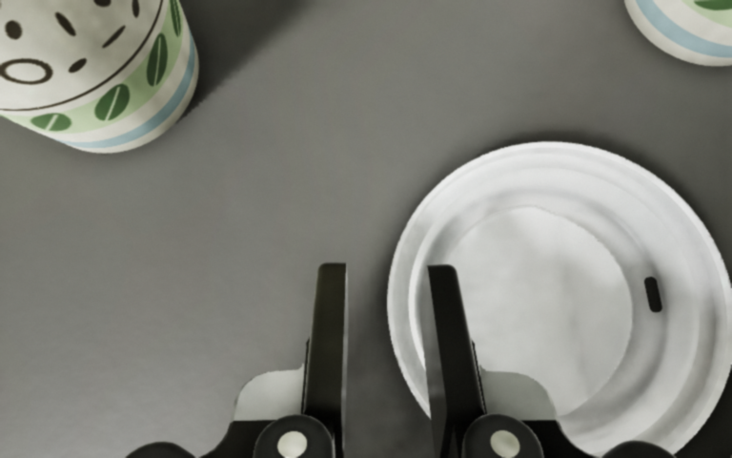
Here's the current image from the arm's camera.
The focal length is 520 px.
Prompt: How much approach distance remains between the fingertips and the point at <519, 348>? [centimetres]
Response: 1.2

Prompt: Along the tool's pointing axis, how far past the tip is the point at <508, 332>? [centimetres]
Response: 1.5

Prompt: Distance of the point at <17, 46> from the gripper fingertips? [centimetres]
Response: 9.3

